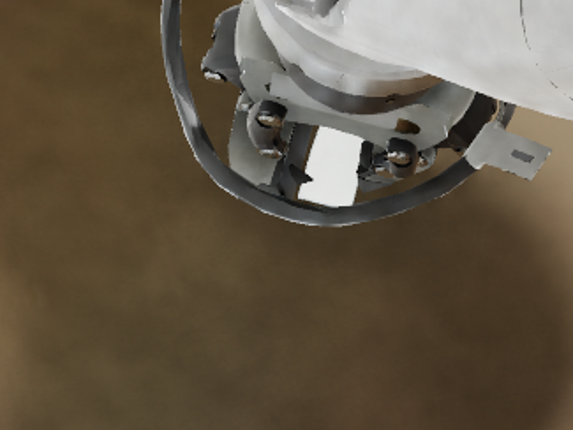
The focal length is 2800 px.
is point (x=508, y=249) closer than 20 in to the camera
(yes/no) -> no
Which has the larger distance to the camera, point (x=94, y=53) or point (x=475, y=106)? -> Point (x=94, y=53) is the farther one.
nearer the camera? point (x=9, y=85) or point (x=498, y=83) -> Point (x=498, y=83), it seems.
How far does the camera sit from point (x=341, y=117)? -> Looks like 35.5 in.
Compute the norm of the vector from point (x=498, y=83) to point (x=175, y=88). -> Close to 9.6 in.
